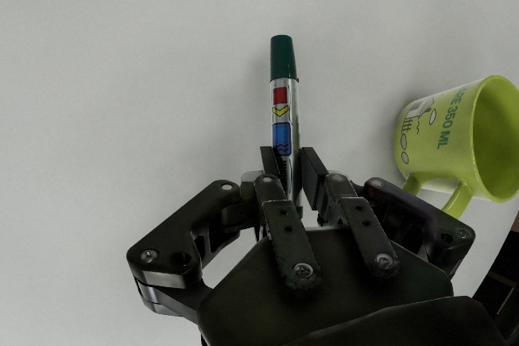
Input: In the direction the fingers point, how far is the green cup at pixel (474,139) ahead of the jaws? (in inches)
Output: 0.9 inches
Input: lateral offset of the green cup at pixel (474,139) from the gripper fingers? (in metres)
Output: Right by 0.188 metres
